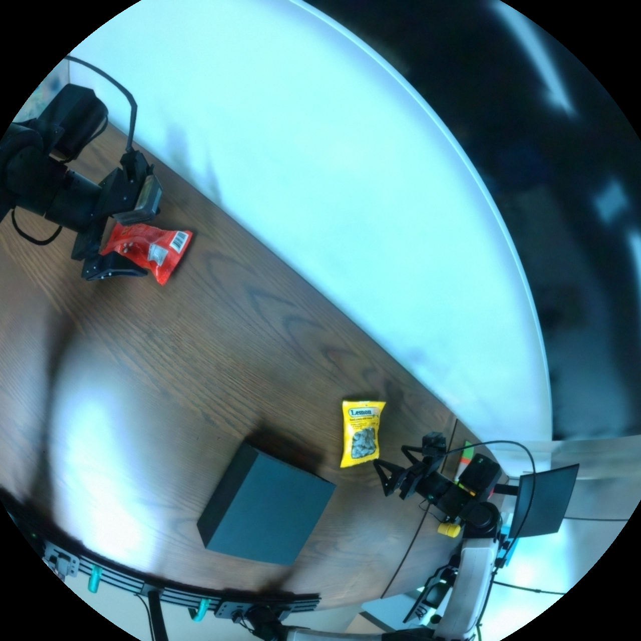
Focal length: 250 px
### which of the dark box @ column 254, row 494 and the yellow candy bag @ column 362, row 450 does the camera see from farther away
the yellow candy bag

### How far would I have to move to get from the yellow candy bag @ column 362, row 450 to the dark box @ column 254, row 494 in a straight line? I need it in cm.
29.2 centimeters

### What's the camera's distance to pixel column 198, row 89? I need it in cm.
28.3 centimeters

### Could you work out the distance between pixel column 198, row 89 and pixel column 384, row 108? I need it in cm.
33.9 centimeters

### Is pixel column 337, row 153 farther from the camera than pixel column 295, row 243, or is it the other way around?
pixel column 295, row 243

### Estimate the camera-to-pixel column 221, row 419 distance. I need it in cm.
39.9 centimeters

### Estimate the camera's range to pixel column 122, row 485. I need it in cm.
26.7 centimeters

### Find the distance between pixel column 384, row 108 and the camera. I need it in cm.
24.7 centimeters

